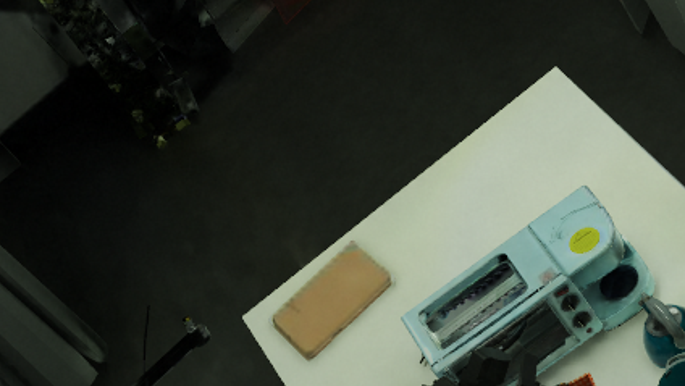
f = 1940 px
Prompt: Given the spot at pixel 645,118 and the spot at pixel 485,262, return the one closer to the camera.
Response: spot at pixel 485,262

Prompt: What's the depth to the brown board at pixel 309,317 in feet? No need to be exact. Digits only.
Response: 14

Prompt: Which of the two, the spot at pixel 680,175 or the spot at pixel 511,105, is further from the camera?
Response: spot at pixel 680,175

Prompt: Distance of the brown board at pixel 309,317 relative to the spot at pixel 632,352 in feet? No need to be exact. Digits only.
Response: 3

